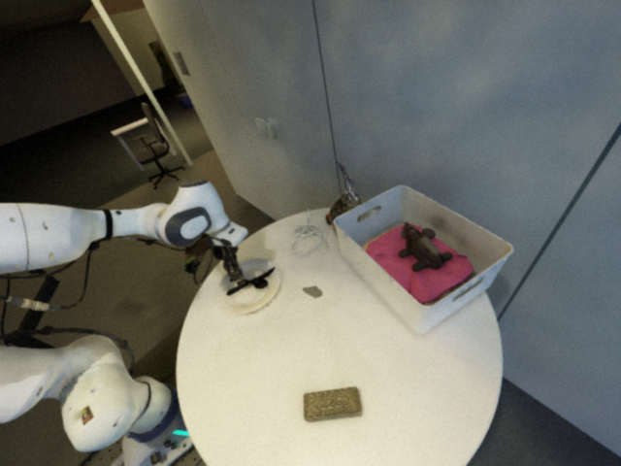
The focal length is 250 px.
**Depth reading at the brown plush toy at [426, 252]?**
0.663 meters.

**Straight-line distance, the clear bag at [351, 200] to the white storage bin at [400, 199]?**
0.203 meters.

**What distance is the spot at pixel [517, 362] from the camera at?**
1.287 meters.

